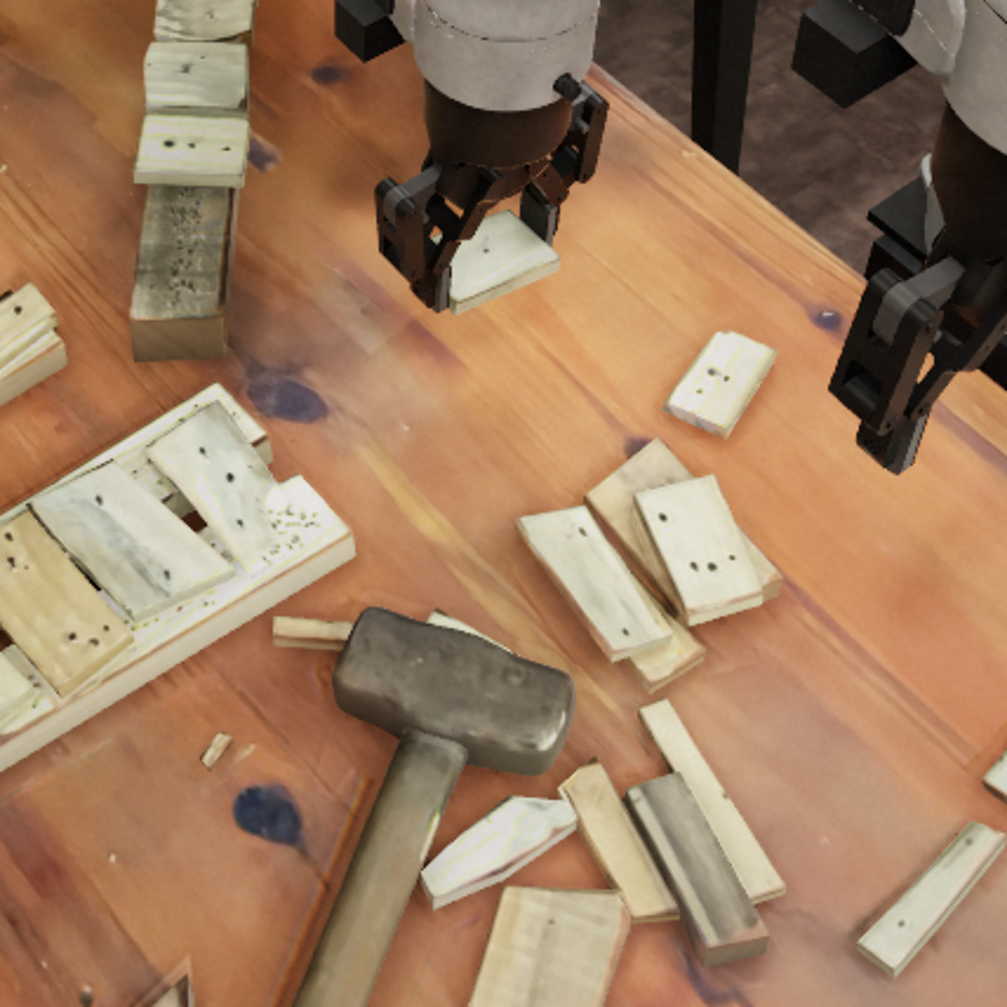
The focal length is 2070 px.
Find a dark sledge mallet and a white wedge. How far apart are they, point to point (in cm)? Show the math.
Dark sledge mallet: pixel (427, 674), depth ≈ 101.6 cm
White wedge: pixel (499, 848), depth ≈ 99.9 cm
Gap across the image ≈ 8.8 cm
Depth gap = 101.6 - 99.9 = 1.7 cm
Straight-line distance = √(gap across the image² + depth gap²) = √(8.8² + 1.7²) = 9.0 cm
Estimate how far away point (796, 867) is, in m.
1.004
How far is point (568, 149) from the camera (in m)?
1.128
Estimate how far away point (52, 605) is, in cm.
105.4
